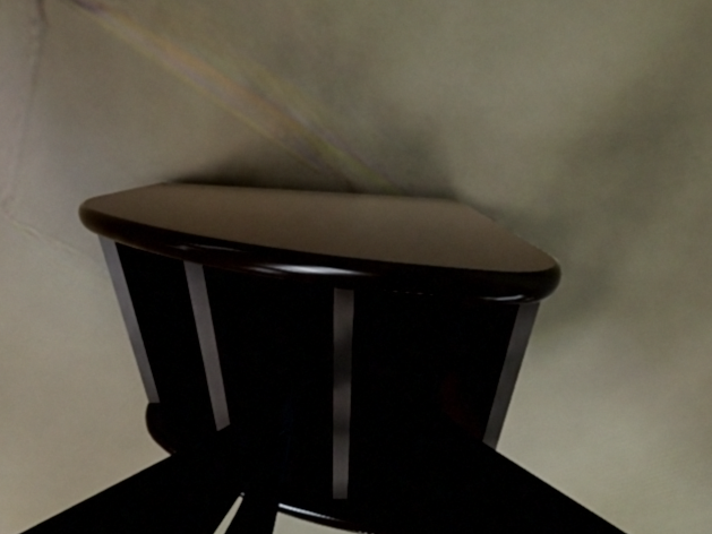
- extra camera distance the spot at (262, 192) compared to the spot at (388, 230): 6 centimetres
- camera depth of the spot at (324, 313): 21 centimetres
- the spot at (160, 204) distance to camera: 14 centimetres
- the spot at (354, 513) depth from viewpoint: 11 centimetres
